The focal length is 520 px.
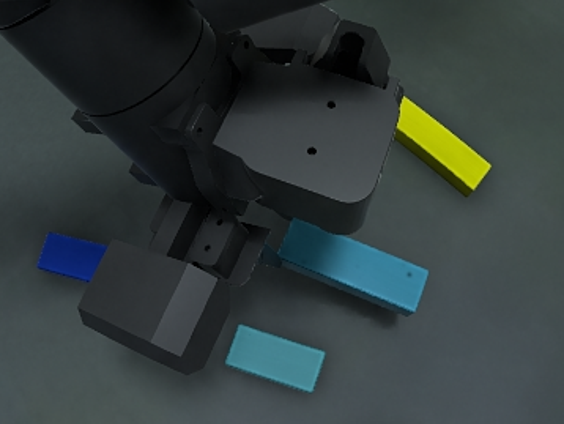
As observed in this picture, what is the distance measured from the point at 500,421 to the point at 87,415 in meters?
0.269

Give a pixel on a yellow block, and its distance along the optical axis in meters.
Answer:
(446,155), 0.355 meters

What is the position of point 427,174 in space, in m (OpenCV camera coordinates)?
(0.105, -0.027, 0.367)

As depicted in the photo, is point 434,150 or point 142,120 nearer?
point 142,120

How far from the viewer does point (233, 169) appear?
0.180 m

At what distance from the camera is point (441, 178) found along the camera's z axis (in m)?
0.366

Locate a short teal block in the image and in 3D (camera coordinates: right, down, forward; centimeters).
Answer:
(282,355), at (0.2, 8.5, 30.3)

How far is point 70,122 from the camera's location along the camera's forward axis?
0.377 m

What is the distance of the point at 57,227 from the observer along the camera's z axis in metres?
0.346

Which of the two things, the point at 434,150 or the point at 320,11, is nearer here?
the point at 320,11

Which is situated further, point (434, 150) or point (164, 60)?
point (434, 150)

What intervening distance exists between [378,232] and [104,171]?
0.651 feet

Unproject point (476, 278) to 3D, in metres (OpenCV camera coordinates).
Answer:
(0.134, 0.043, 0.340)

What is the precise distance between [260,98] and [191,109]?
0.089 feet

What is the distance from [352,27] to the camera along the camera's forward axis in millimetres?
183

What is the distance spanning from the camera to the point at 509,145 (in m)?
0.378

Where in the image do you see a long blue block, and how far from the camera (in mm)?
(315, 262), 289 mm

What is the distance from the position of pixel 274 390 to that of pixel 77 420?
0.129 metres

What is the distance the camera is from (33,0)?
12.5 cm

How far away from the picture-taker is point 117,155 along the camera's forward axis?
1.204 feet
